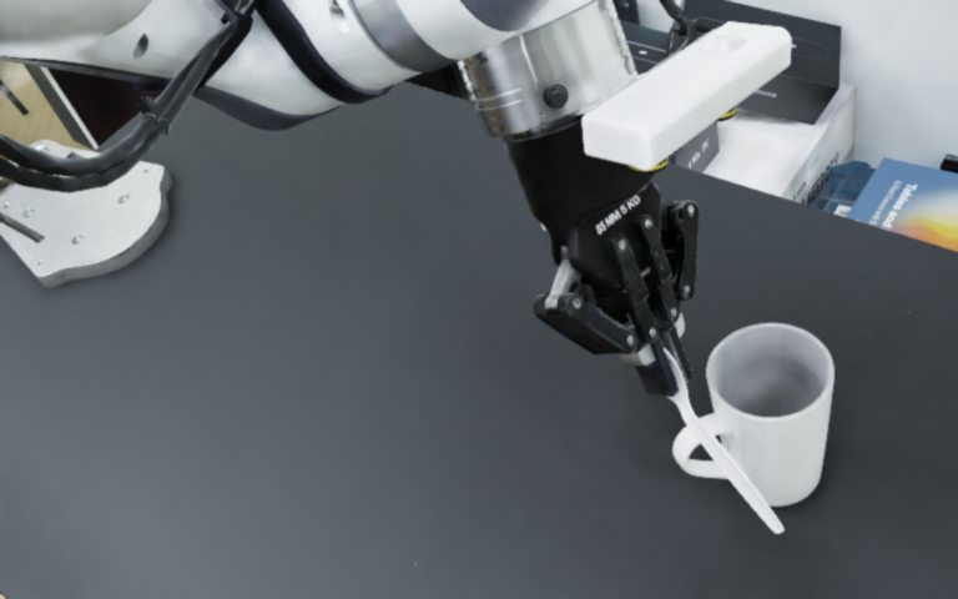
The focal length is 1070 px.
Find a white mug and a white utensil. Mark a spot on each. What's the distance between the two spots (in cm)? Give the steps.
White mug: at (757, 393), depth ~ 82.1 cm
White utensil: at (755, 502), depth ~ 62.3 cm
Offset across the image ~ 7.0 cm
Depth offset = 82.1 - 62.3 = 19.8 cm
Total distance = sqrt(offset across the image**2 + depth offset**2) = sqrt(7.0**2 + 19.8**2) = 21.0 cm
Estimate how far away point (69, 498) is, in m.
0.98
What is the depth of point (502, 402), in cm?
93.9
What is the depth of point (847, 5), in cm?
133.0
